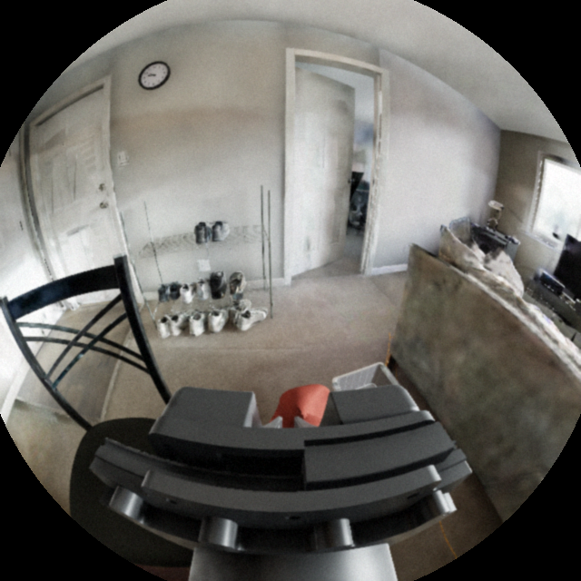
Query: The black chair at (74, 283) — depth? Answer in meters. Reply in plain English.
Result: I'd estimate 0.33 m.
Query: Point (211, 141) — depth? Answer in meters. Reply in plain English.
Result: I'd estimate 1.25 m.
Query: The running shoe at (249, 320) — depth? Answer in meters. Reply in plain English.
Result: I'd estimate 1.48 m.
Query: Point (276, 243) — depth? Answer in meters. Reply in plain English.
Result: I'd estimate 1.80 m.
